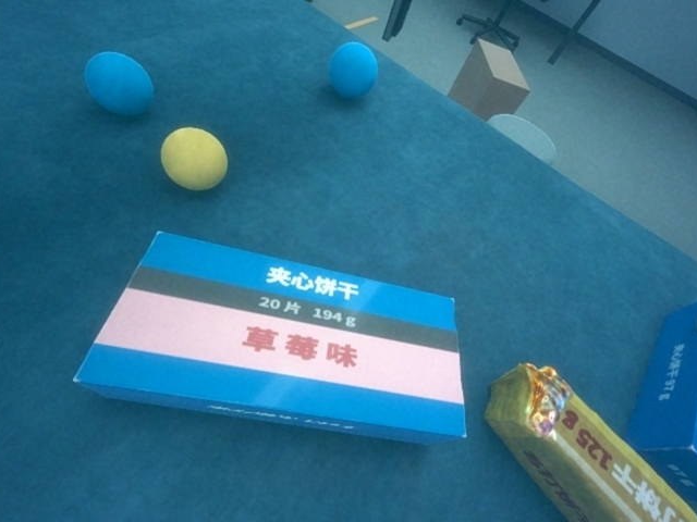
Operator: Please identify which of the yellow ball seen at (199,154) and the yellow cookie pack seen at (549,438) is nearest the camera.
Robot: the yellow cookie pack
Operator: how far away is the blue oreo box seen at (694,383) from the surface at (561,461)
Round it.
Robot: 16 cm
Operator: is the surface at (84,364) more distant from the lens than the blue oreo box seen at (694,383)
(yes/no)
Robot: no
